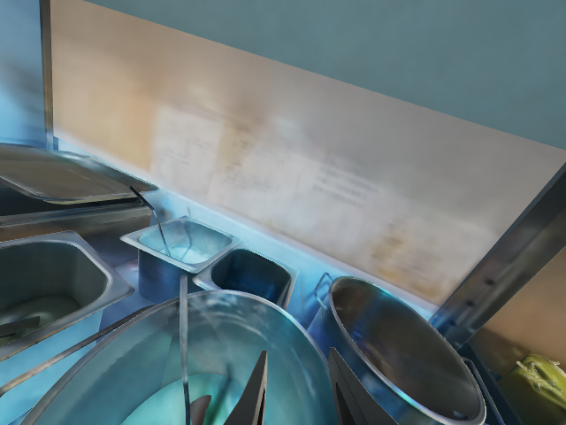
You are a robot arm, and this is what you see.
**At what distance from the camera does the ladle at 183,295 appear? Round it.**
0.19 m

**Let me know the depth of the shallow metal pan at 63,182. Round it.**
0.36 m

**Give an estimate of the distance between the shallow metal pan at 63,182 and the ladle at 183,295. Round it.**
0.43 m

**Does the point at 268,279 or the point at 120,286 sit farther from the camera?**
the point at 268,279

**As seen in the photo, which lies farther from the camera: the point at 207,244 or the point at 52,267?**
the point at 207,244

